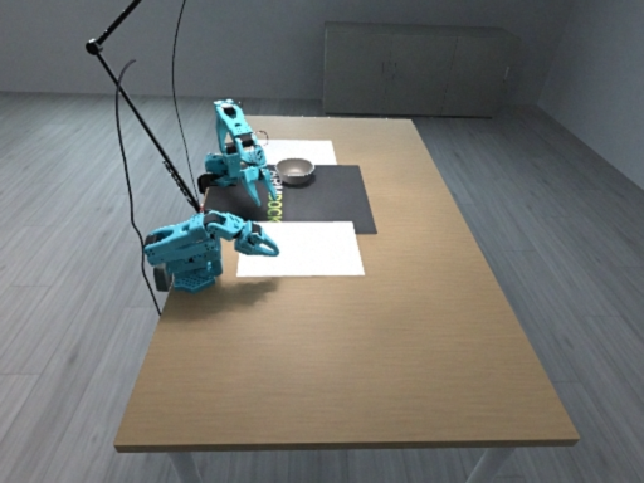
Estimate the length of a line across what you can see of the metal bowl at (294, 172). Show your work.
Real span ≈ 11.6 cm
Edges: (276, 170), (313, 170)
Apparent span = 313 - 276 = 37 px
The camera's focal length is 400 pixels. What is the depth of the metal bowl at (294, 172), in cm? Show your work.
Depth = focal length · real span / apparent span = 400 · 11.6 / 37 = 125.4 cm
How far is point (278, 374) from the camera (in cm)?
73.4
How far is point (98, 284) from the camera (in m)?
1.912
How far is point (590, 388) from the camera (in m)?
1.574
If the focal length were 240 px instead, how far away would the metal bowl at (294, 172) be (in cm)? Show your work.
Depth = focal length · real span / apparent span = 240 · 11.6 / 37 = 75.2 cm
